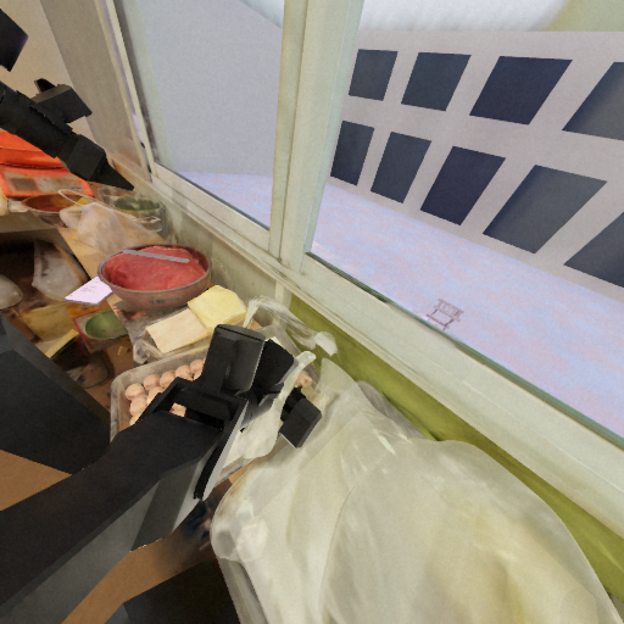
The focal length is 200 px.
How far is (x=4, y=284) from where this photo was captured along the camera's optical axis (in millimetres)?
850

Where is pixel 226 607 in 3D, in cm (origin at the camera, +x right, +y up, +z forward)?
(-15.5, -53.2, 36.3)

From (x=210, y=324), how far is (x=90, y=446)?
67.7 cm

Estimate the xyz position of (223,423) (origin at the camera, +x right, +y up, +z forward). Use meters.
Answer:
(-0.092, -0.116, 0.209)

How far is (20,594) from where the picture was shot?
6.1 cm

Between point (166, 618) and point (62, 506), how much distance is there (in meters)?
0.398

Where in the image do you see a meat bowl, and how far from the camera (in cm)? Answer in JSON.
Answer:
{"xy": [185, 291], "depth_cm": 51.2}

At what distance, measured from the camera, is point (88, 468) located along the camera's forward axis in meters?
0.110

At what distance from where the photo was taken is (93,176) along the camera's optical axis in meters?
0.349

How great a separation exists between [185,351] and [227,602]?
0.463 metres

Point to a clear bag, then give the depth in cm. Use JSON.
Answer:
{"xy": [285, 316], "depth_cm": 47.3}

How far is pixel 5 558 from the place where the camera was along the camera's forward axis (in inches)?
2.65

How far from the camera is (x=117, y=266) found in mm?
475

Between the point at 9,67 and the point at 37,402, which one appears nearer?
the point at 9,67

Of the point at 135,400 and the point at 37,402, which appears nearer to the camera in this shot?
the point at 135,400

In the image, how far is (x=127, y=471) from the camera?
0.379 ft

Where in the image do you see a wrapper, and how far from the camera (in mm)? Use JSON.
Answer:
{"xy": [182, 324], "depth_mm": 464}

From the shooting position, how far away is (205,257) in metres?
0.618

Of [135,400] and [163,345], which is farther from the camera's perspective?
[163,345]

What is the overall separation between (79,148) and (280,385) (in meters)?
0.483
